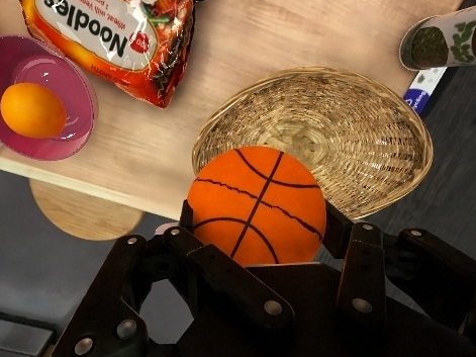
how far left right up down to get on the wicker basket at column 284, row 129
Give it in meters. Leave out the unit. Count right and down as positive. [+0.066, -0.029]
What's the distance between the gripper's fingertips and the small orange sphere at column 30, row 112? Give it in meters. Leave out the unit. 0.234
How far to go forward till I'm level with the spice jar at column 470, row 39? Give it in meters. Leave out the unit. 0.066
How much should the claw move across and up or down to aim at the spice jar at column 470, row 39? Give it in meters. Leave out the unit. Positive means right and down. [+0.179, -0.110]
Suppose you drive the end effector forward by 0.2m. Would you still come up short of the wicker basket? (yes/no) No
